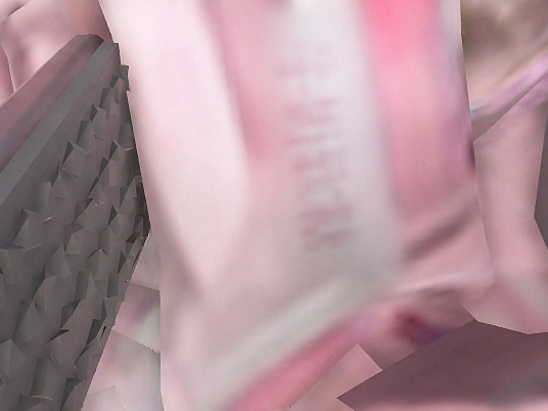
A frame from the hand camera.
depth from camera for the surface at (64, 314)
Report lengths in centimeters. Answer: Around 6.8 cm.
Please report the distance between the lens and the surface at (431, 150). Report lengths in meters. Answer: Its depth is about 0.091 m.
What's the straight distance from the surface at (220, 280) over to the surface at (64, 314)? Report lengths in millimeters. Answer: approx 25 mm
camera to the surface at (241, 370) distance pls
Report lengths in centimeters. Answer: Around 9.4 cm.
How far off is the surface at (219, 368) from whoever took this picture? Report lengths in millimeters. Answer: It's 93 mm away.
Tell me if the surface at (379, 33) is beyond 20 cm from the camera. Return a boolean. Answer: False
